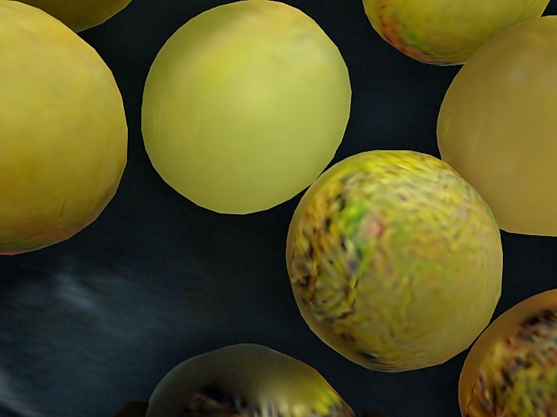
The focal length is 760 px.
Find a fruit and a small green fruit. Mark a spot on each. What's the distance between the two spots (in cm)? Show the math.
Fruit: pixel (382, 282), depth ≈ 10.5 cm
Small green fruit: pixel (266, 98), depth ≈ 10.1 cm
Offset in the image plane ≈ 2.9 cm
Depth offset = 10.5 - 10.1 = 0.4 cm
Distance = √(offset in the image plane² + depth offset²) = √(2.9² + 0.4²) = 2.9 cm
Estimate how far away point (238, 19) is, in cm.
10.5
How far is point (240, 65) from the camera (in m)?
0.101
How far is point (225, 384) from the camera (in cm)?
10.1
